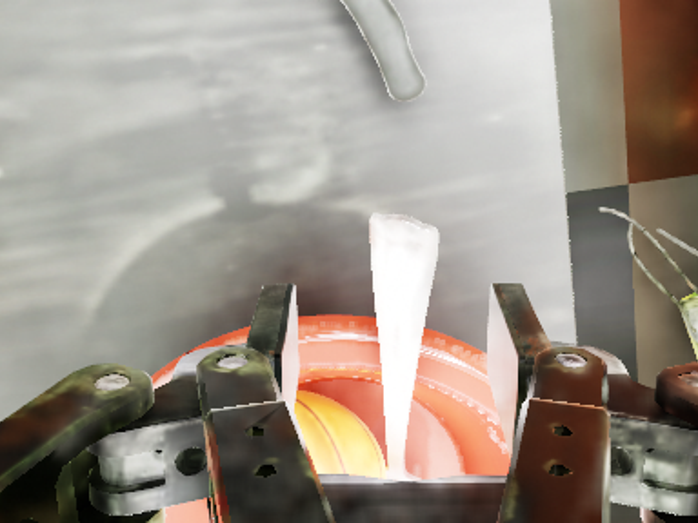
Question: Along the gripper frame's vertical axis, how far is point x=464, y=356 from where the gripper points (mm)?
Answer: Down: 38 mm

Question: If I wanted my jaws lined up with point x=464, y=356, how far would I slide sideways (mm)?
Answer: Right: 24 mm

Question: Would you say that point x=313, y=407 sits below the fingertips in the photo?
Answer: Yes

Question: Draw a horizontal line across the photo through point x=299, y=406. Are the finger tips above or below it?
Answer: Above

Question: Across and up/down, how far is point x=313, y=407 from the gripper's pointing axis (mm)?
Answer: Left: 24 mm, down: 65 mm

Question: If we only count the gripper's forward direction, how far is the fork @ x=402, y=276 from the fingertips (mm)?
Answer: 37 mm

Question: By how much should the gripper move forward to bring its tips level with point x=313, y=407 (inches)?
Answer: 3.1 in

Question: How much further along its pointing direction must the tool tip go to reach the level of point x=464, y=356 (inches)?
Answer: 2.4 in

